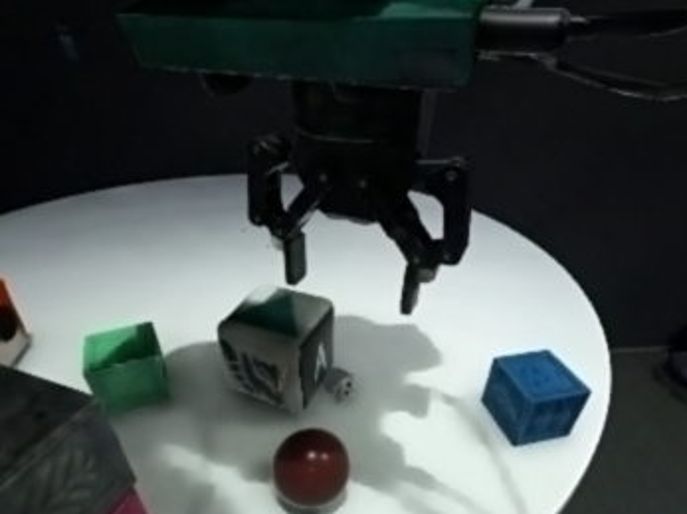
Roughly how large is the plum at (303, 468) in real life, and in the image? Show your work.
Actual span ≈ 5.3 cm
Edge pixels: (271, 468), (350, 468)
Span in the image = 350 - 271 = 79 px
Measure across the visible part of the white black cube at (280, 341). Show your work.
Actual span ≈ 12.3 cm
Edge pixels: (264, 284), (300, 412)
Span in the image = √((300 - 264)² + (412 - 284)²) = 133 px
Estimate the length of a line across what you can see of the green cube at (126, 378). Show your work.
Actual span ≈ 7.3 cm
Edge pixels: (113, 330), (135, 408)
Span in the image = √((135 - 113)² + (408 - 330)²) = 81 px
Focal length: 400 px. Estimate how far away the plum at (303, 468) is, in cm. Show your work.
Depth = focal length × actual span / span in the image = 400 × 5.3 / 79 = 26.8 cm
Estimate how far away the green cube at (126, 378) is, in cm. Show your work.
Depth = focal length × actual span / span in the image = 400 × 7.3 / 81 = 36.0 cm
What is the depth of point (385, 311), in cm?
49.3
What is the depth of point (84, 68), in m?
0.961
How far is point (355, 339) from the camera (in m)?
0.444
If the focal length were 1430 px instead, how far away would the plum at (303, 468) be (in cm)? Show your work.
Depth = focal length × actual span / span in the image = 1430 × 5.3 / 79 = 95.9 cm
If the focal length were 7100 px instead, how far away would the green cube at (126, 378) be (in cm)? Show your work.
Depth = focal length × actual span / span in the image = 7100 × 7.3 / 81 = 639.9 cm
